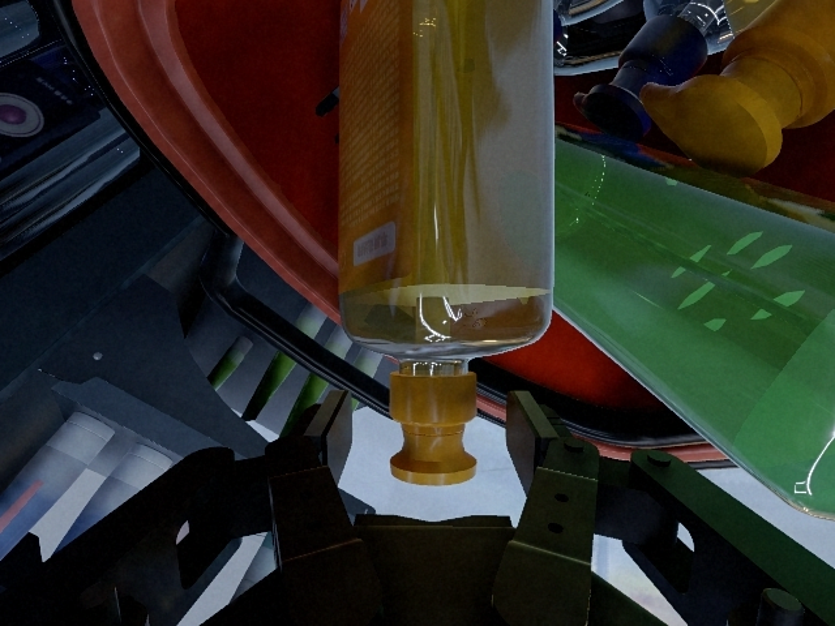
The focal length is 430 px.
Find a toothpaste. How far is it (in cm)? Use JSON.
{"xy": [84, 447], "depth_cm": 32.7}
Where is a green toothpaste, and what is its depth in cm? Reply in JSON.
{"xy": [281, 371], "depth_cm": 50.1}
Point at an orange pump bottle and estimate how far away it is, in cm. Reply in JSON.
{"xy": [484, 115], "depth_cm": 13.2}
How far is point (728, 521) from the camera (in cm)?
8.1
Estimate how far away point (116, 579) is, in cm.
7.2
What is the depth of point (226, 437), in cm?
36.2
